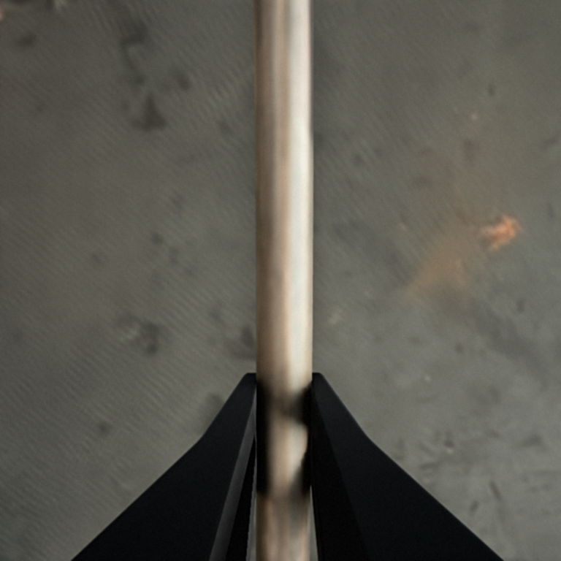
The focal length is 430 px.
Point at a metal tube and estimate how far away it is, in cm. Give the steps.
Position in the image: (292, 522)
Edge pixels: (255, 280), (312, 280)
Apparent span = 312 - 255 = 57 px
True span ≈ 1.3 cm
Depth = focal length × true span / apparent span = 430 × 1.3 / 57 = 9.8 cm
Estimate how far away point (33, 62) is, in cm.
15.9
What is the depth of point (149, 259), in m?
0.163
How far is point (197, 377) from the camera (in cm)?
16.6
